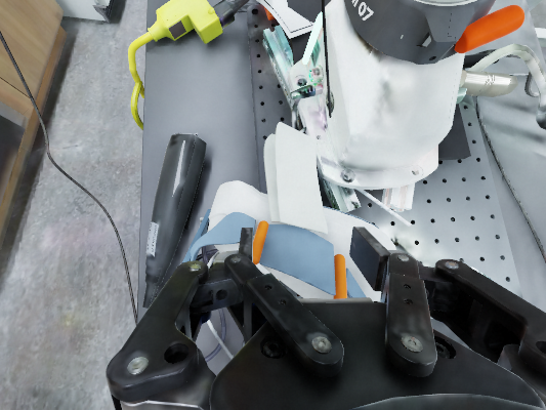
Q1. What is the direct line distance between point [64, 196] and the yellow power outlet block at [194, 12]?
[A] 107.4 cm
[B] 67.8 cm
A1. [A] 107.4 cm

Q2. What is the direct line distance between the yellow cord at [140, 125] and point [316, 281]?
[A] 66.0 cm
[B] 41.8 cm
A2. [B] 41.8 cm

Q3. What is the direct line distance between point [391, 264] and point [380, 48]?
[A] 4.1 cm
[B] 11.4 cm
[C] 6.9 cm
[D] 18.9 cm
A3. [D] 18.9 cm

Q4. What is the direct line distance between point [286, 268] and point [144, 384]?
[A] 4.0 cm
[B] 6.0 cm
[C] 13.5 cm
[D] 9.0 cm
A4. [C] 13.5 cm

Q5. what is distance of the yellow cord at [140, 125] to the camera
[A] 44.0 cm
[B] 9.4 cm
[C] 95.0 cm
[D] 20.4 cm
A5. [A] 44.0 cm

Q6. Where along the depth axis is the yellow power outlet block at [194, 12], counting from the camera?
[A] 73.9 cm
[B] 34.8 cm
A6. [B] 34.8 cm

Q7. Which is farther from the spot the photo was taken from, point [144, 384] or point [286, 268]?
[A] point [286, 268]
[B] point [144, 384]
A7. [A] point [286, 268]

